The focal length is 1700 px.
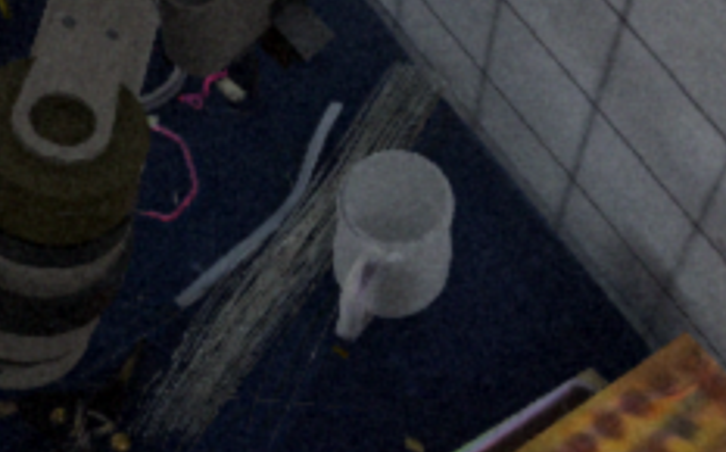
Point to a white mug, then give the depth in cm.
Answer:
[397, 260], 110.7 cm

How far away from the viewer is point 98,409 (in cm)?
115.4

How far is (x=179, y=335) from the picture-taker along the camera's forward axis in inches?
46.84

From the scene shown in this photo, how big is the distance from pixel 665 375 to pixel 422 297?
0.18 meters

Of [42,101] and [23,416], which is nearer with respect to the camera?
[42,101]

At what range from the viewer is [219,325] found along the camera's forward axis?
3.909 ft

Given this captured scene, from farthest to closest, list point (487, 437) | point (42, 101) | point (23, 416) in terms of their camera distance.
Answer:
point (23, 416), point (487, 437), point (42, 101)

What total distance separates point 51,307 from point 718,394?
548 millimetres

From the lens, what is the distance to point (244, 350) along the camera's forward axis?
118.8 centimetres

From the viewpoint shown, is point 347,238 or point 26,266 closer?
point 26,266

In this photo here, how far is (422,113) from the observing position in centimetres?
127.1

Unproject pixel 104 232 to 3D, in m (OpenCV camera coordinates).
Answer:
(-0.095, 0.002, 0.628)

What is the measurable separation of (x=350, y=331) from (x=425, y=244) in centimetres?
8.7

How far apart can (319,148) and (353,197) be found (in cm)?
10.6

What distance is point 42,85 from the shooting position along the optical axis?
24.36 inches

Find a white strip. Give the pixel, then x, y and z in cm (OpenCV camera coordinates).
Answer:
[235, 254], at (-9.1, 2.0, 121.5)

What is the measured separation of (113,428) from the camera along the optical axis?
1.15 metres

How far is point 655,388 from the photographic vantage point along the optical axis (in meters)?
1.07

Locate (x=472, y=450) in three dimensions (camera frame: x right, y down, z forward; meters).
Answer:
(0.069, 0.142, 1.077)
